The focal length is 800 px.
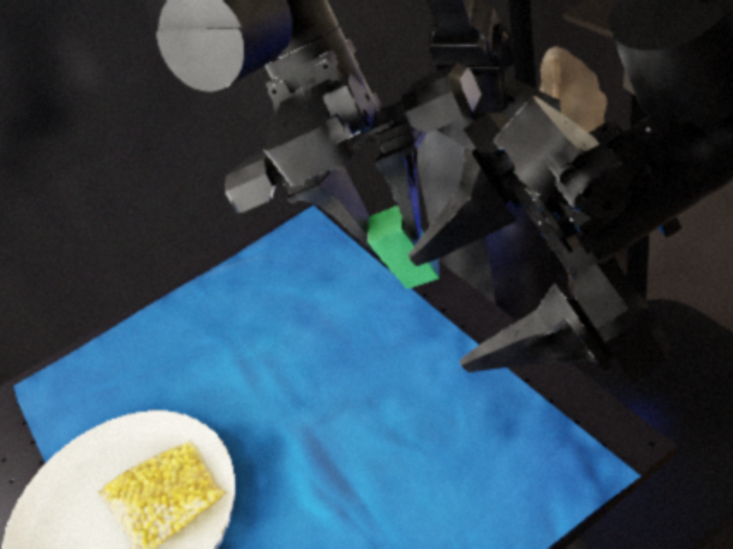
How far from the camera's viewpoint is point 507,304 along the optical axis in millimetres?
1156

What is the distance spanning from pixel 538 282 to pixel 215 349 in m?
0.550

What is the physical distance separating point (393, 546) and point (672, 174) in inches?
13.94

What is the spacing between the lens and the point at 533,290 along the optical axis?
1176 millimetres

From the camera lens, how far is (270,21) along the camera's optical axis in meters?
0.465

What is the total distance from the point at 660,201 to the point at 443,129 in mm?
592

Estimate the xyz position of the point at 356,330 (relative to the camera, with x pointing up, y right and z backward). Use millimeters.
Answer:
(-55, -10, -784)

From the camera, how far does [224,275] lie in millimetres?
878

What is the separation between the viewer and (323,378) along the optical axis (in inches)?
29.25

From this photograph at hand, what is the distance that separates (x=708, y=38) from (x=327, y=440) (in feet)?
1.518

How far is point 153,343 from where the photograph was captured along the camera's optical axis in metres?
0.830

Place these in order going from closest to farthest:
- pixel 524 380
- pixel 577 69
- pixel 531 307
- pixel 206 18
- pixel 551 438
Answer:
pixel 206 18, pixel 551 438, pixel 524 380, pixel 531 307, pixel 577 69

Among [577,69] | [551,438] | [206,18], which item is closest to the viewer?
[206,18]

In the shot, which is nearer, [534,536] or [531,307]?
[534,536]

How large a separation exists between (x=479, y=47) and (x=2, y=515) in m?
0.673

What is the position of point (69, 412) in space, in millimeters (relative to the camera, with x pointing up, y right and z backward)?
(-136, -292, -786)

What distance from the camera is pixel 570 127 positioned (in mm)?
420

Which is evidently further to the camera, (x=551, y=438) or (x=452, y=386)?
(x=452, y=386)

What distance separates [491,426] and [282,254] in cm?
33.2

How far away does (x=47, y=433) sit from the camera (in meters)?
0.773

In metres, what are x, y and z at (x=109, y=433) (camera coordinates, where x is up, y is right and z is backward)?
(-0.146, -0.236, -0.732)

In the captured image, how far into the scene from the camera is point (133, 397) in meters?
0.782
